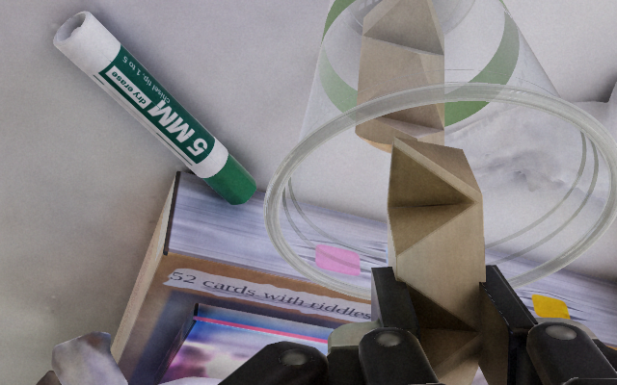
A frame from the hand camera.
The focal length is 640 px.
Estimate the distance between the fingertips and the green white marker located at 75,44.
Answer:
~6 in.
